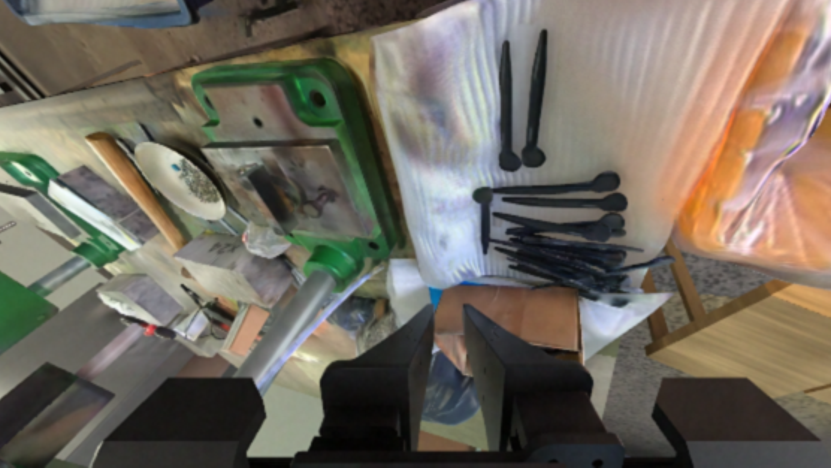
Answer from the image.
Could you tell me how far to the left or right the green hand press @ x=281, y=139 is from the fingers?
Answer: Left 5.6 inches.
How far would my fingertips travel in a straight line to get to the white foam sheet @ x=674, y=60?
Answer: 7.0 inches.
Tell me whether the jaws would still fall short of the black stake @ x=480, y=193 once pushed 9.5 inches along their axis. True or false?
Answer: False.
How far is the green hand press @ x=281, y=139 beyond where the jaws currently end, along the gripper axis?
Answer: 4.6 inches.
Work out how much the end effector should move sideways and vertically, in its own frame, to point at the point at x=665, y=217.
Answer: Right 6.3 inches, then up 1.4 inches.
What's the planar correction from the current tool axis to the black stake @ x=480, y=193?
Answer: Right 1.2 inches, then up 1.7 inches.
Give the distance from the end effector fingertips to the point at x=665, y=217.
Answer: 6.8 inches.
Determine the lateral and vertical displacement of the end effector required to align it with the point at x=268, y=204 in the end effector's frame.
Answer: Left 6.2 inches, then up 1.2 inches.
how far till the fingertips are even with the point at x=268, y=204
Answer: 4.2 inches.
